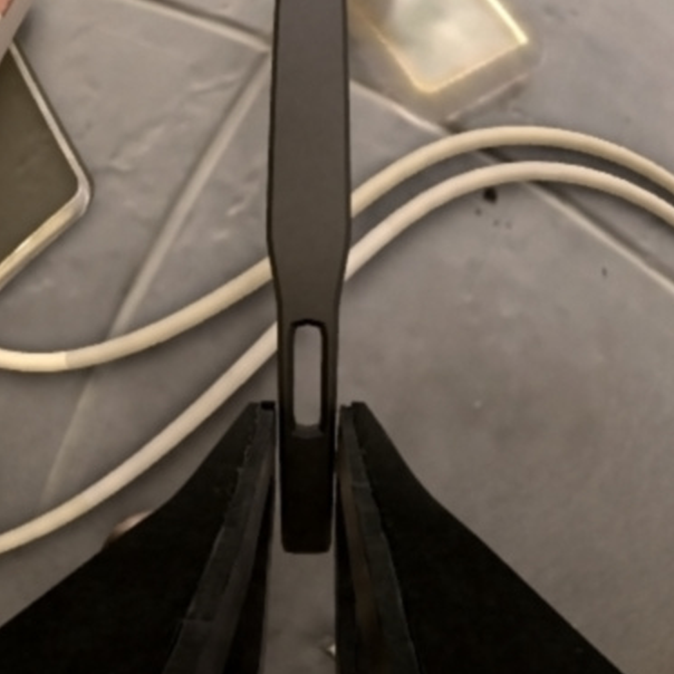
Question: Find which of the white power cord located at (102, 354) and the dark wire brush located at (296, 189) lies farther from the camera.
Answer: The white power cord.

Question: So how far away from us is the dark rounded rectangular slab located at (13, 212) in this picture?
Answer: About 0.209 m.

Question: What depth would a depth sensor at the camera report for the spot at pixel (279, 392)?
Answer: About 0.095 m.

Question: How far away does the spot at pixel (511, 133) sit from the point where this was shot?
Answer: About 0.215 m.

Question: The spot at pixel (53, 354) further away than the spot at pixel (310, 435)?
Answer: Yes.

